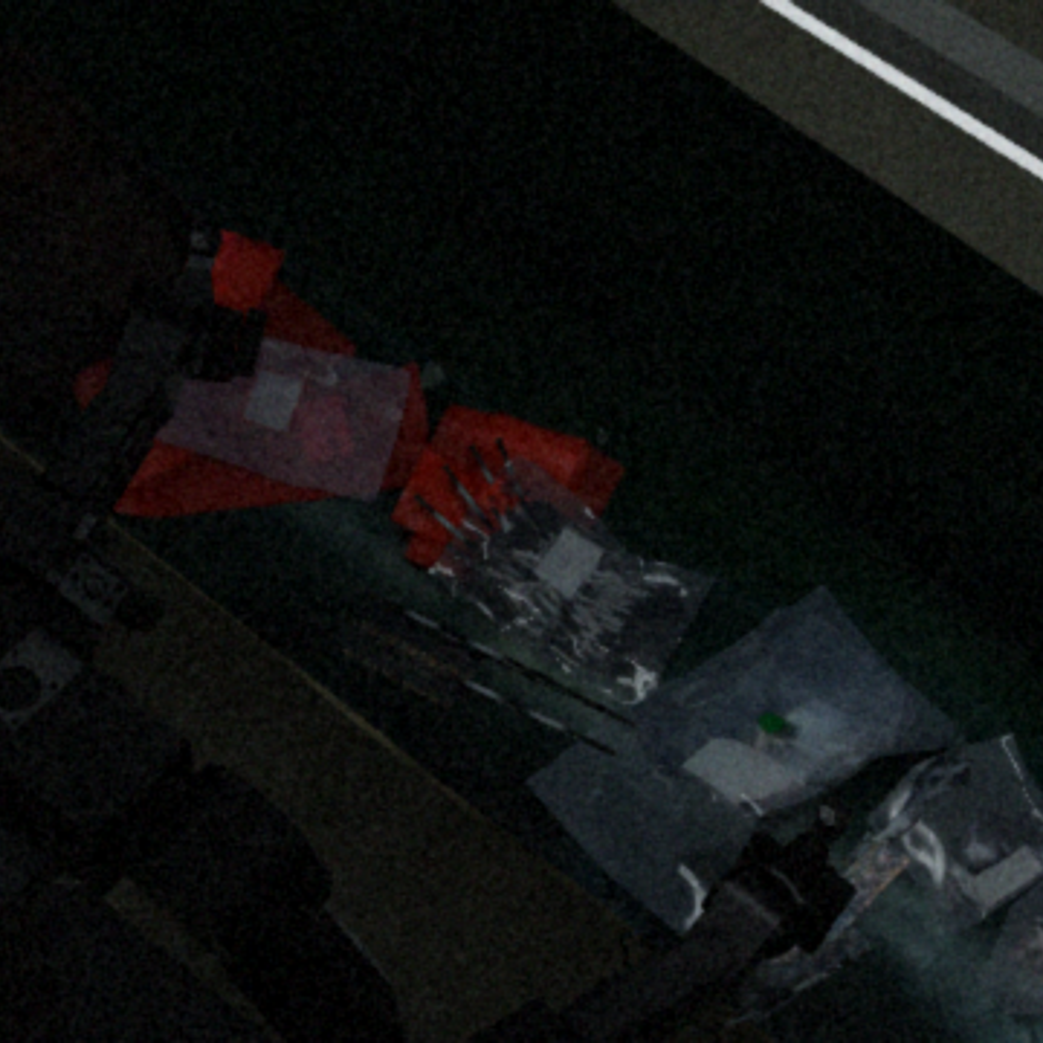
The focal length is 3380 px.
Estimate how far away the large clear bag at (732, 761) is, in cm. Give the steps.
Real span: about 34.1 cm
Opposite edges: (594, 860), (880, 657)
Span in pixels = sqrt((880 - 594)^2 + (860 - 657)^2) = 351 px
Distance from the camera = focal length * real span / span in pixels = 3380 * 34.1 / 351 = 328.4 cm
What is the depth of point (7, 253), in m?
3.460
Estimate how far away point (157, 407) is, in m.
3.152
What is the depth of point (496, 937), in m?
3.936
